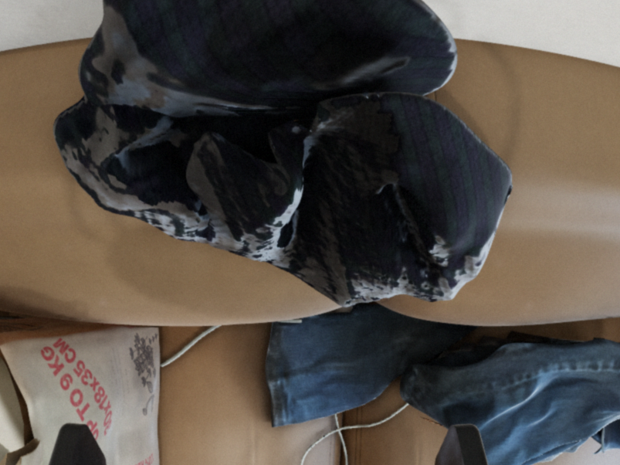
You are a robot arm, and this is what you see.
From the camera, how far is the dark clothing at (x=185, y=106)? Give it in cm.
22.9 cm
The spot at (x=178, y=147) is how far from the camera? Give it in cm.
25.2 cm
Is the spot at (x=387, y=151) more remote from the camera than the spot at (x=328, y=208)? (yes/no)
No
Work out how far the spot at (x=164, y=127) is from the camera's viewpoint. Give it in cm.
24.1 cm
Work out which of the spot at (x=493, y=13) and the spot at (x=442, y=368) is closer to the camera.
The spot at (x=493, y=13)
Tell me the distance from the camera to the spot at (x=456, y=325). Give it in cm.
70.4 cm
